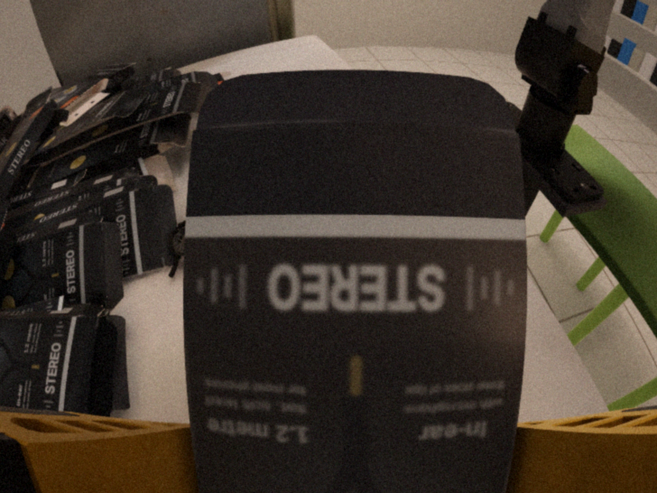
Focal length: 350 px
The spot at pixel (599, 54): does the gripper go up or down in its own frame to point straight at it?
up
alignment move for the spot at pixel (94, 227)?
left: 199 mm, up: 82 mm
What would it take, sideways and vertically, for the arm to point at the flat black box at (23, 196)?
left: 338 mm, up: 124 mm
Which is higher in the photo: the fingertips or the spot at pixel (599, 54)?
the spot at pixel (599, 54)
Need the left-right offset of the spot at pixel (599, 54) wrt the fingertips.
right: 254 mm
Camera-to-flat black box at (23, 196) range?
253 mm
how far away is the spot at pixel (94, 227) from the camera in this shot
228 mm
